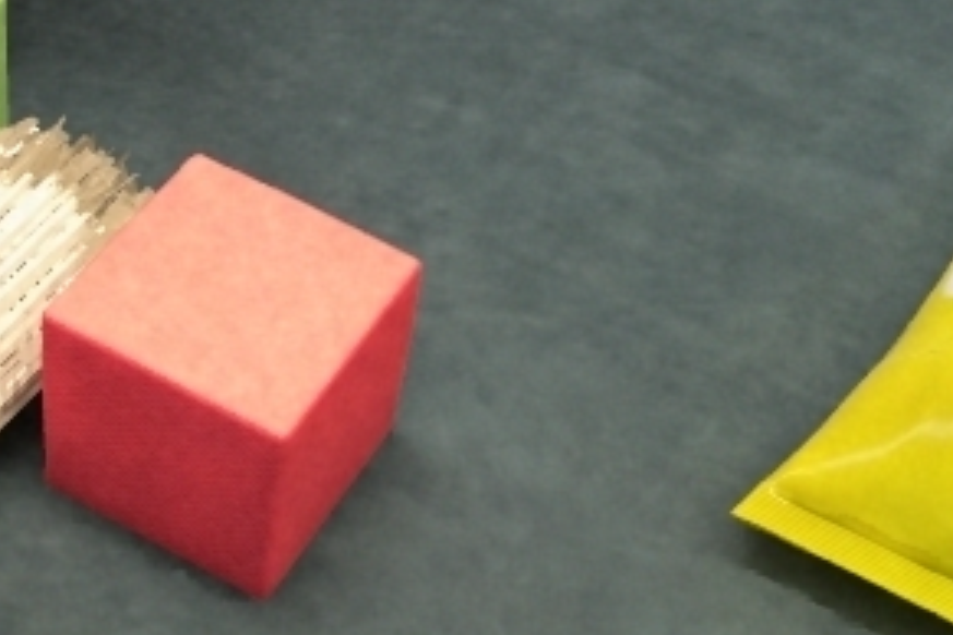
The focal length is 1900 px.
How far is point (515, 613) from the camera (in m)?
0.498
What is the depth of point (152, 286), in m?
0.469
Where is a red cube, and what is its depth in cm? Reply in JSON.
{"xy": [230, 283], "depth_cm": 47.2}
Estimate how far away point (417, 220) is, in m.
0.596
